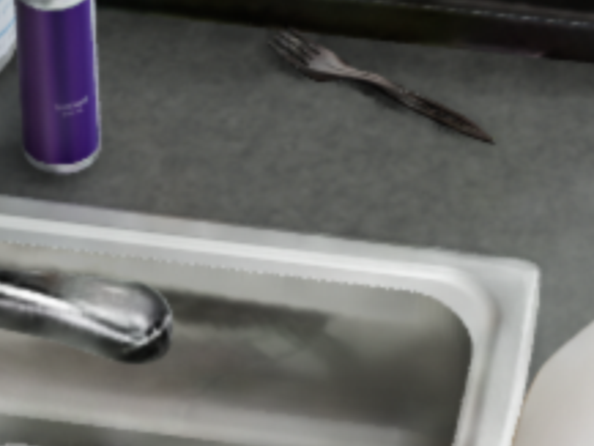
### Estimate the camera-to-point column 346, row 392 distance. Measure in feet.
9.4

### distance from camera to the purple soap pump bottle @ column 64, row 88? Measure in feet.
9.2

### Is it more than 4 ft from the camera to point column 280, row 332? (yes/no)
Yes.

